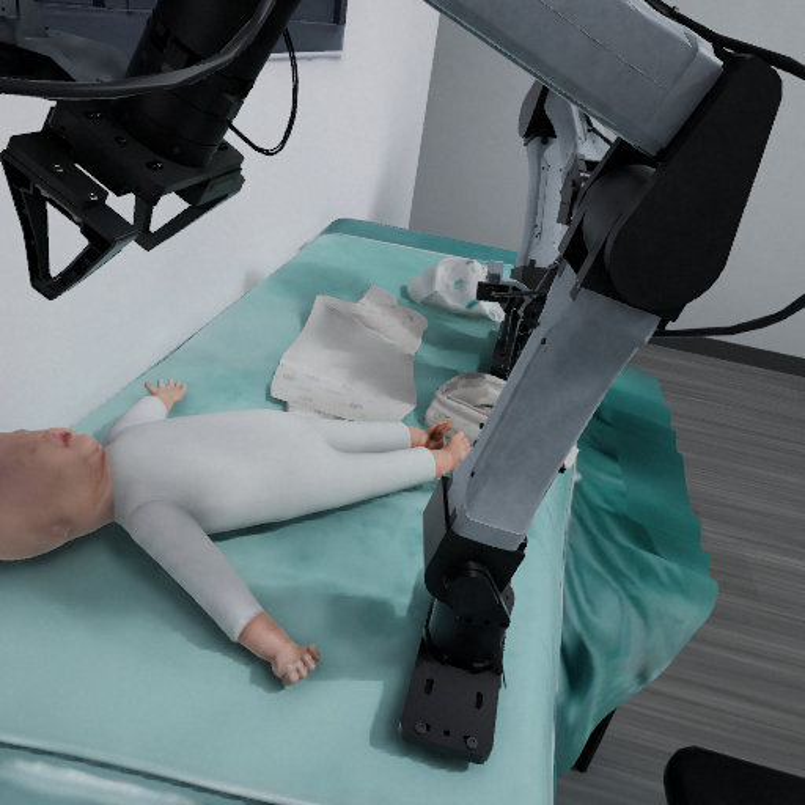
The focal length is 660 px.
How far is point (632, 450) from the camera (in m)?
1.188
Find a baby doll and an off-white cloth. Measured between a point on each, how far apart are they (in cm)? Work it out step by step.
Baby doll: at (69, 499), depth ≈ 56.5 cm
Off-white cloth: at (354, 357), depth ≈ 103.9 cm
Gap across the image ≈ 25.9 cm
Depth gap = 103.9 - 56.5 = 47.4 cm
Straight-line distance = √(gap across the image² + depth gap²) = √(25.9² + 47.4²) = 54.0 cm
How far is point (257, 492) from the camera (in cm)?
62.4
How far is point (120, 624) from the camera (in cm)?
55.9
